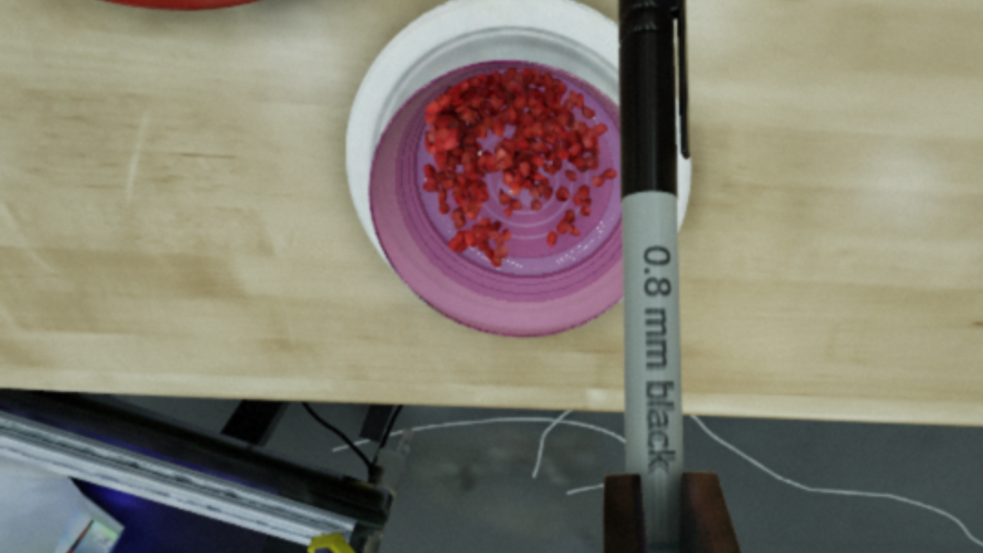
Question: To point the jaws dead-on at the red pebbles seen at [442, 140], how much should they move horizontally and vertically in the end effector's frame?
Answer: Left: 7.4 cm, then up: 3.3 cm.

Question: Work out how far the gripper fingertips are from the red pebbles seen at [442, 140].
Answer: 19.8 cm.

